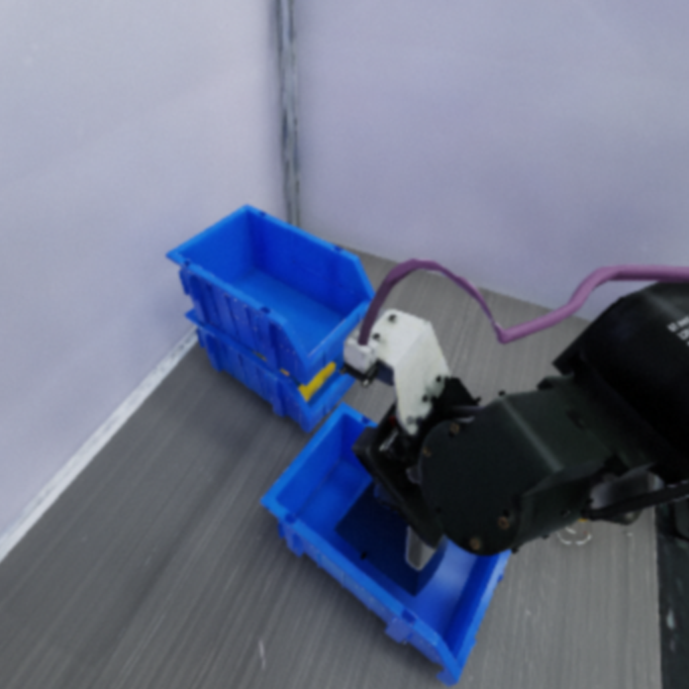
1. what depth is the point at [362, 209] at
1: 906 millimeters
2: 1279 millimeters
1
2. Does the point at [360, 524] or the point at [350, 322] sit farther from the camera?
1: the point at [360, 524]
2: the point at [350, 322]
2
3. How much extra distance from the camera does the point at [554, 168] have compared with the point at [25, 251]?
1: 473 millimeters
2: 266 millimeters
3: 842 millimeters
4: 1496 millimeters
2
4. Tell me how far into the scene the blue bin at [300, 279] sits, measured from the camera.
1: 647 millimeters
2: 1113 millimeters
1
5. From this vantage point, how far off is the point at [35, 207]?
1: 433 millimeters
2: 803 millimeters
1
